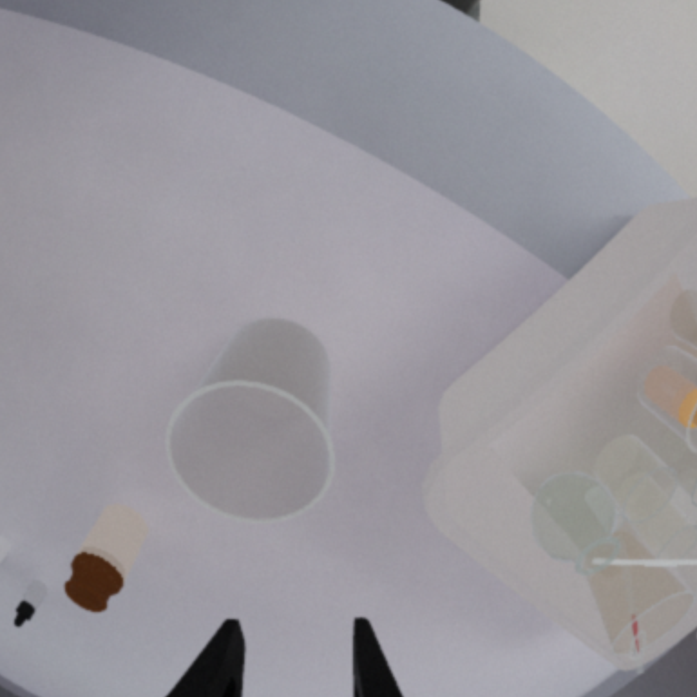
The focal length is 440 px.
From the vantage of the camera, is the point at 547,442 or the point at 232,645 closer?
the point at 232,645

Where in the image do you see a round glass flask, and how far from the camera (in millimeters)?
(585,525), 237 millimeters

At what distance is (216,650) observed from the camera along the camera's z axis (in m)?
0.079

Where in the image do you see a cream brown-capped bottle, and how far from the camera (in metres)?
(129, 534), 0.280 metres

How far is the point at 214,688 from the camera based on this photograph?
2.72 inches

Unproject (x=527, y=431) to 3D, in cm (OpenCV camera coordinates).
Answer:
(12.4, 5.8, 28.4)

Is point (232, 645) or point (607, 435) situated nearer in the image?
point (232, 645)

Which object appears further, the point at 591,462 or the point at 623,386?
the point at 591,462

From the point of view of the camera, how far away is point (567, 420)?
28.3 cm

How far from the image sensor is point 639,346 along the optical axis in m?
0.265

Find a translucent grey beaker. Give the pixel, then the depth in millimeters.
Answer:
(274,404), 272 millimeters

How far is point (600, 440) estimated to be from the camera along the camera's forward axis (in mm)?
291

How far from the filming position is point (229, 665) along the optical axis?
0.080 metres

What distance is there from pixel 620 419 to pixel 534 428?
2.95 inches

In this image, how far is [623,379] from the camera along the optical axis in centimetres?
27.4

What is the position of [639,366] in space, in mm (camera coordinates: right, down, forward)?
(211, 15, 271)

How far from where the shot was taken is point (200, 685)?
6.7cm

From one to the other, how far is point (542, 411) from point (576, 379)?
0.033 m

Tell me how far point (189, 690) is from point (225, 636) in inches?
0.83

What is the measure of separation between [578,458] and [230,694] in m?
0.294
